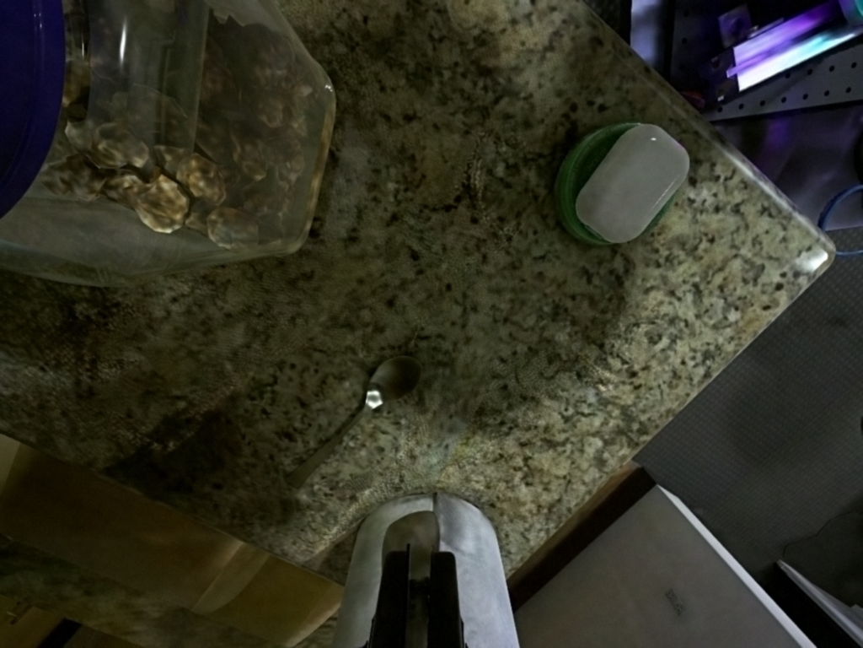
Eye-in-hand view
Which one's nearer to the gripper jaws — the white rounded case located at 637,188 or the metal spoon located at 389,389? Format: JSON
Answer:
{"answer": "metal spoon"}
